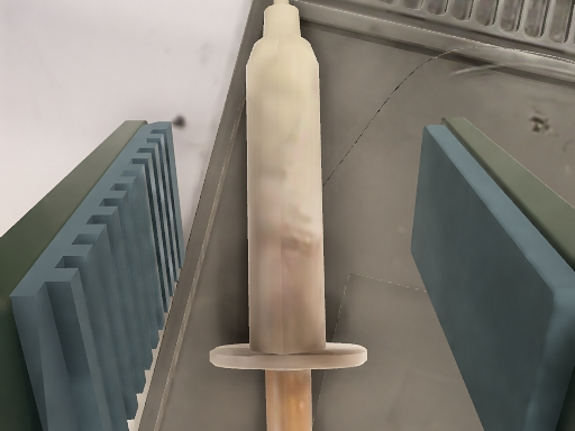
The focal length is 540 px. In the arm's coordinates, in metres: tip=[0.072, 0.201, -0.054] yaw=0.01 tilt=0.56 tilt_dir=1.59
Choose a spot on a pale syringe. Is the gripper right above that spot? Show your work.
Pale syringe: pixel (273, 293)
Spot straight below the gripper: (293, 212)
Offset right in the picture: about -0.004 m
Offset up in the picture: about -0.018 m
Picture right, in the arm's axes = (cos(yaw), sin(yaw)) = (cos(0.01), sin(0.01)) = (1.000, 0.010)
Picture up, in the arm's axes = (-sin(yaw), cos(yaw)) = (-0.010, 1.000)
Move = offset right * picture right + offset up * picture up = -0.004 * (1.000, 0.010) + (-0.018) * (-0.010, 1.000) = (-0.004, -0.018) m
New position = tip + move = (0.072, 0.201) + (-0.004, -0.018) = (0.068, 0.183) m
Distance to move = sqrt((-0.004)^2 + (-0.018)^2) = 0.018 m
Lined up (within 0.02 m)? 0.018 < 0.02, so yes
